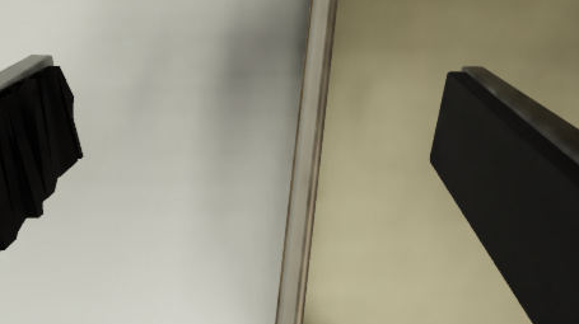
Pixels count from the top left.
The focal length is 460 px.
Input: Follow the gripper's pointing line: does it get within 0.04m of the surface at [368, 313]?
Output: No
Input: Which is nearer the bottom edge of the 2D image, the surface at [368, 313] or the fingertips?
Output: The surface at [368, 313]
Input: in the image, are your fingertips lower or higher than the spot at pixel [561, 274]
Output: Higher
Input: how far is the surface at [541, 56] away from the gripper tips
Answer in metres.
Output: 0.132
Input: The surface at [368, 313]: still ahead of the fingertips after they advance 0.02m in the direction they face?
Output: Yes
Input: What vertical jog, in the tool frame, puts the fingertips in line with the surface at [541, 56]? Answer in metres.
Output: 0.013 down
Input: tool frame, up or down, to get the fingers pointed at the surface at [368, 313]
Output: down
